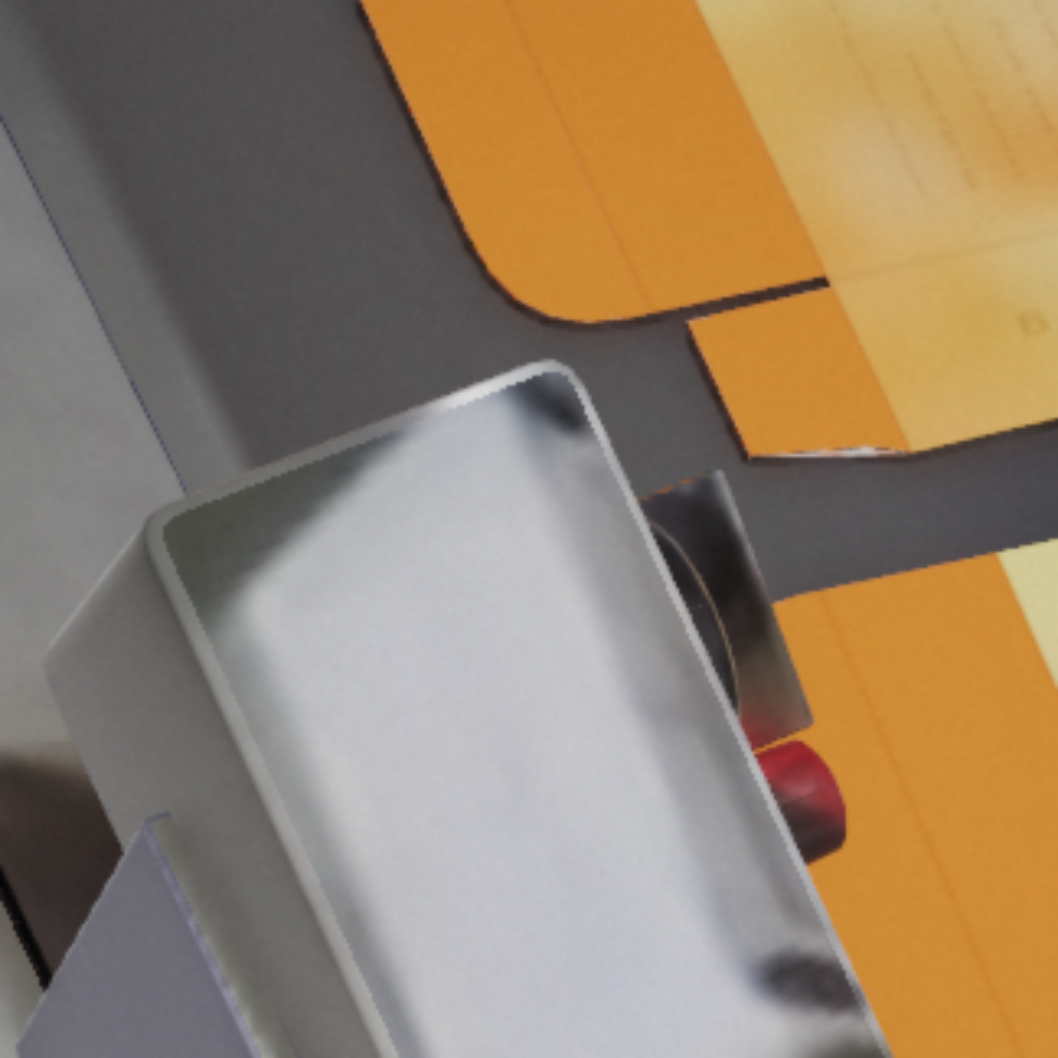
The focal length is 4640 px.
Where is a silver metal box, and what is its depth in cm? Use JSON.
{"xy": [471, 720], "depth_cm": 52.9}
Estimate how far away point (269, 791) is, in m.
0.520
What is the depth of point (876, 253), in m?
0.709
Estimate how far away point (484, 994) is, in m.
0.523
